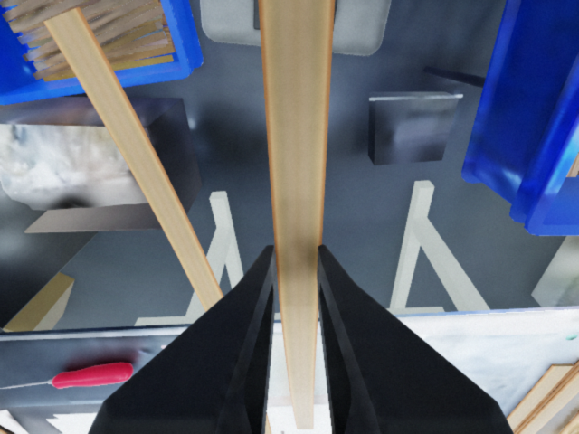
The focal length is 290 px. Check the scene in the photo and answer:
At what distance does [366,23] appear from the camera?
28.69 inches

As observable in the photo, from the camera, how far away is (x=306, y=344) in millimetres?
159

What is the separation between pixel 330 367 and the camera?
9.3 cm

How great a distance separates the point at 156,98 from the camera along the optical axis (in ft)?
3.31

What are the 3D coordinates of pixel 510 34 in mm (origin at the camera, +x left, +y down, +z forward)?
(-366, -302, 486)

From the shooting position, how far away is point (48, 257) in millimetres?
1076

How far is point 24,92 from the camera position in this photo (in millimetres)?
823

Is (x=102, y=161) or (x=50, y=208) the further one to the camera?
(x=50, y=208)

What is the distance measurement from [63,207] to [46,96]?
36.3cm

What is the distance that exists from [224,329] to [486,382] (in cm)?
31.5

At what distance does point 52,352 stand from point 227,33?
76.6cm

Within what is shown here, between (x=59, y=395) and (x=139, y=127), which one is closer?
(x=139, y=127)

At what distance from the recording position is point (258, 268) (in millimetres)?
92

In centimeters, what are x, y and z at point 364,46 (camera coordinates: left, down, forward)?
(-19.3, -44.2, 76.1)

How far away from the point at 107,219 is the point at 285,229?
110.9cm

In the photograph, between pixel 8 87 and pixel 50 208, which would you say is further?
pixel 50 208

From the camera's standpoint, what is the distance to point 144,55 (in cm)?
86.2

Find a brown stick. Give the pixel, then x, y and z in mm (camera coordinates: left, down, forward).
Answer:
(522, 412), at (-239, 201, 301)
